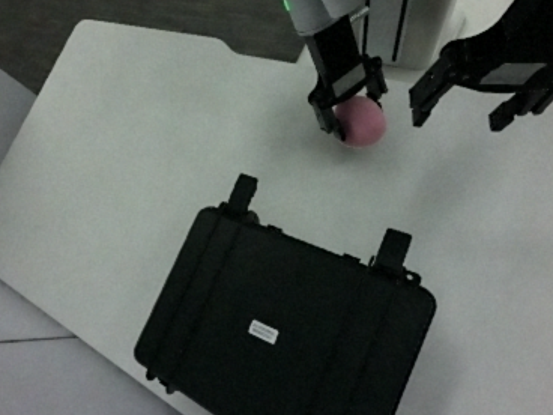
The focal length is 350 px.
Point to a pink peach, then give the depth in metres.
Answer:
[358,113], 0.474 metres

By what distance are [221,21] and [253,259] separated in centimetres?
158.1

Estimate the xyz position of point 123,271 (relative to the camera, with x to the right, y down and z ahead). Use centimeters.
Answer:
(-26.8, 11.0, 54.7)

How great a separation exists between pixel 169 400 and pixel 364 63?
1.713 ft

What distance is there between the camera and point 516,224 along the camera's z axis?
19.07 inches

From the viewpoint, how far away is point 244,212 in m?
0.41

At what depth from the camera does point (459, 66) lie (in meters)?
0.29

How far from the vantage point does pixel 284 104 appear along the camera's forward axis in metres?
0.59

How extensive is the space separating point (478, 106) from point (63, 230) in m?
0.69

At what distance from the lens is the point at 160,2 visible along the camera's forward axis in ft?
5.78

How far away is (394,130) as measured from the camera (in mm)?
545

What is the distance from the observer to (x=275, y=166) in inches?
21.99

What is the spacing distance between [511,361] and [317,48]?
0.41m

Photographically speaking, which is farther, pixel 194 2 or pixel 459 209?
pixel 194 2

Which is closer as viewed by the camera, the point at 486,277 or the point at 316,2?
the point at 316,2

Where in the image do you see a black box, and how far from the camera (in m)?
(323, 345), 0.351 m

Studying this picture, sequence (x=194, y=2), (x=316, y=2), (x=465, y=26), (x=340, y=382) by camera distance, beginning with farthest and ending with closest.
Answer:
1. (x=194, y=2)
2. (x=465, y=26)
3. (x=316, y=2)
4. (x=340, y=382)

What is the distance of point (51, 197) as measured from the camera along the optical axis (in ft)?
2.03

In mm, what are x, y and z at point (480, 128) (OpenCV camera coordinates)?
(252, -101, 527)
